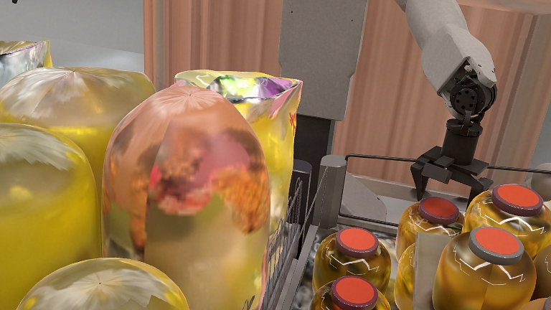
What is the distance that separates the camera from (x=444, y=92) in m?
1.156

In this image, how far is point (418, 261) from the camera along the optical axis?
1.024 m

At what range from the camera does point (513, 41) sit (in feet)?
7.707

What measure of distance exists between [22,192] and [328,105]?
2.882ft

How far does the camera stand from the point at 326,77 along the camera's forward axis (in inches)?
59.20

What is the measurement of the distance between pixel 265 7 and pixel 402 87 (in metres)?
0.617

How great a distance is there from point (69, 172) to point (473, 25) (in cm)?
187.3

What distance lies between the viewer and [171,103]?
0.881 m

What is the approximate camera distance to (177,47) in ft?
8.769

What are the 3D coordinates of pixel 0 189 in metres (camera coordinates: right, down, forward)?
(-0.334, 0.042, 0.785)

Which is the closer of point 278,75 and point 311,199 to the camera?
point 311,199

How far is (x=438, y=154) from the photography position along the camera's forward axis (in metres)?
1.166

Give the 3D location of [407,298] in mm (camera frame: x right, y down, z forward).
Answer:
(224, 243, 1093)

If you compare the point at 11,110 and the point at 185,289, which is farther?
the point at 11,110

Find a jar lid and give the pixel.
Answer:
(434, 206)

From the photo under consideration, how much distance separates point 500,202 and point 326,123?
67.7cm

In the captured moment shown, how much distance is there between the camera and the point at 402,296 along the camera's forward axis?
1.105m

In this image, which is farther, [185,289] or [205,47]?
[205,47]
